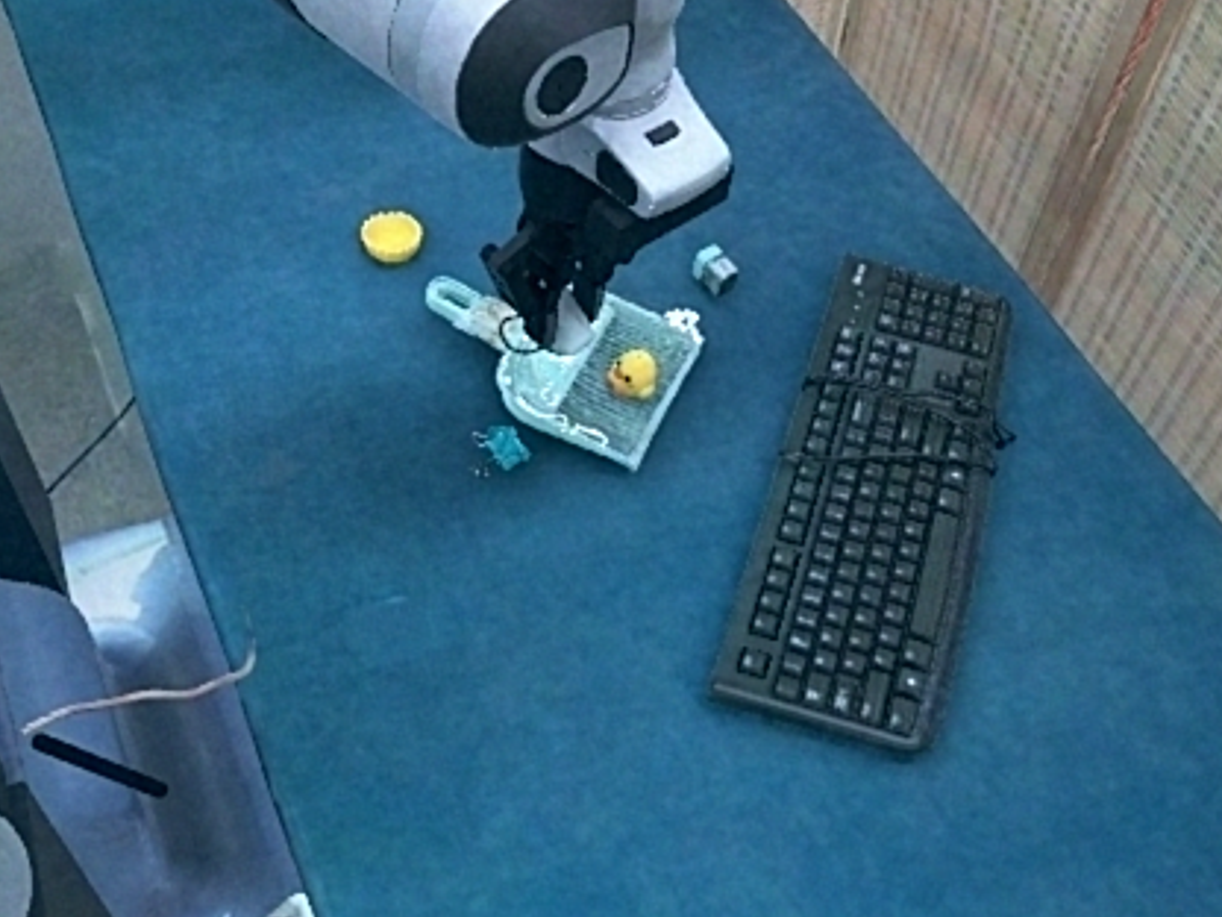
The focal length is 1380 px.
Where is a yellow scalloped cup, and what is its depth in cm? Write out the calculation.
Position in the image: (377, 236)
Endpoints: (362, 236), (420, 236)
Size in the image = 420 - 362 = 58 px
Physical size: about 4.6 cm
Distance = focal length * physical size / size in the image = 1380 * 4.6 / 58 = 109.4 cm
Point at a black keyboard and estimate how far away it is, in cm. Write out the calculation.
Position in the image: (847, 471)
Endpoints: (775, 475), (983, 533)
Size in the image = sqrt((983 - 775)^2 + (533 - 475)^2) = 216 px
Physical size: about 15.5 cm
Distance = focal length * physical size / size in the image = 1380 * 15.5 / 216 = 99.0 cm
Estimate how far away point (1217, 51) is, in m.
1.303
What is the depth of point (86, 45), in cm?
123.5
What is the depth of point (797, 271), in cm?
114.9
